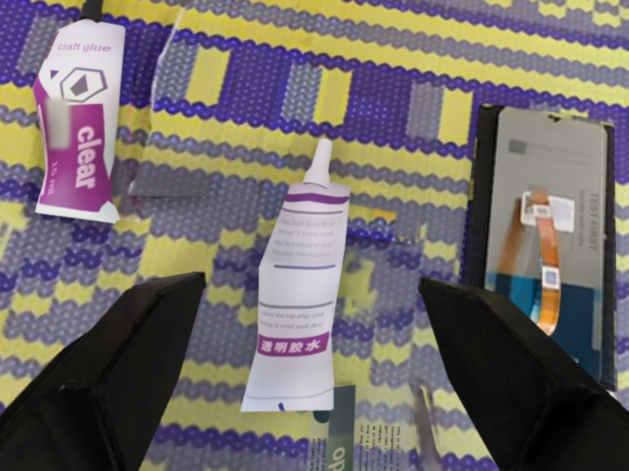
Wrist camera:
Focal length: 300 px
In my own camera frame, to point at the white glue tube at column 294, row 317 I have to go down.
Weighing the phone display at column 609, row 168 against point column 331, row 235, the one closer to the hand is point column 331, row 235.
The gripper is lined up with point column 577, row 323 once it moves 6 inches to the right and 2 inches down.
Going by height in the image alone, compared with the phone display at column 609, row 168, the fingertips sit lower.
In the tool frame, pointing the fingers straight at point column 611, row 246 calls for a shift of 7 inches to the right and 1 inch down.
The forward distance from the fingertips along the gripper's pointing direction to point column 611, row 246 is 3 inches.
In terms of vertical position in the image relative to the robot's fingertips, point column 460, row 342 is further down.
